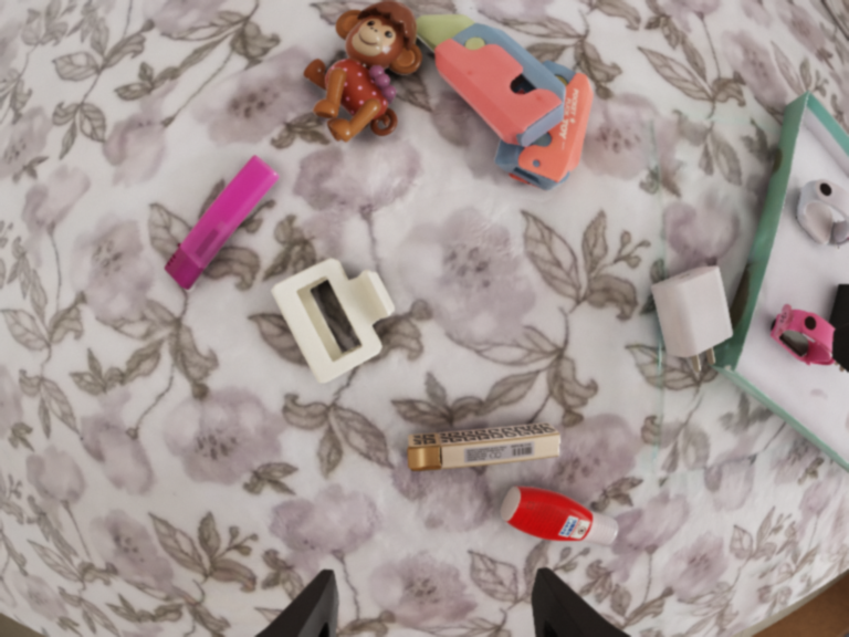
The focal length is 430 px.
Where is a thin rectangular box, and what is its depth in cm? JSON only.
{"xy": [511, 448], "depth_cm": 21.3}
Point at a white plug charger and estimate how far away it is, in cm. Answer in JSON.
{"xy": [681, 322], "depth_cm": 20.9}
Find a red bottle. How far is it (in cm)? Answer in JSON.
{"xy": [524, 515], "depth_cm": 21.8}
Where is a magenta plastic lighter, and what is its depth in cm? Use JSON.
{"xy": [209, 229], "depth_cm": 20.7}
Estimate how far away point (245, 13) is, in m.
0.210
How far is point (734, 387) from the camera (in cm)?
24.2
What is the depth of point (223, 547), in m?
0.230
